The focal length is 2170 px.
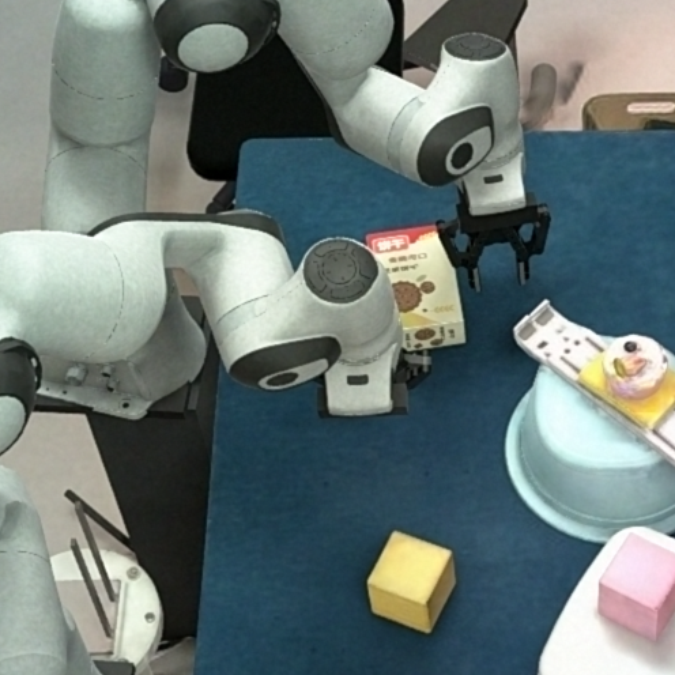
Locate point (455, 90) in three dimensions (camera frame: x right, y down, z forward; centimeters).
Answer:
(12.9, -27.0, 236.9)

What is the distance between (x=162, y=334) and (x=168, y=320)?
0.059 ft

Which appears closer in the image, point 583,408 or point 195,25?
point 195,25

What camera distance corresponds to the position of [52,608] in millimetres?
2027

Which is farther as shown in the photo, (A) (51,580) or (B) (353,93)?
(B) (353,93)

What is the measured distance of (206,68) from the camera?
2.083m

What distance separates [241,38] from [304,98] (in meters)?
1.135

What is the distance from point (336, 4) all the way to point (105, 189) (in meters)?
0.335

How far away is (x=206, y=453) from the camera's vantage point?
2670 millimetres

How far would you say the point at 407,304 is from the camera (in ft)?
8.483

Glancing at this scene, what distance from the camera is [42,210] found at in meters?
2.307

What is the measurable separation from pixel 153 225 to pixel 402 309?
63.5 centimetres

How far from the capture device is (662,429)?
7.770 ft

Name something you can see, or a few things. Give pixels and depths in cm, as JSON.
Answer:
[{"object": "yellow square slab", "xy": [664, 395], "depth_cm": 237.8}, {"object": "yellow cube", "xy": [411, 587], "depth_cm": 233.8}, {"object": "pink cube", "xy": [651, 574], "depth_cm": 221.0}]

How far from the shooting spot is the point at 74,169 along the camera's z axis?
90.58 inches

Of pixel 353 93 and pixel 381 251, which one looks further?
pixel 381 251

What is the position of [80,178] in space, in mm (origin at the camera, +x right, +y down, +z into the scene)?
(-270, -167, 2291)

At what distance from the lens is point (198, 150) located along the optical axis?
3.157 m
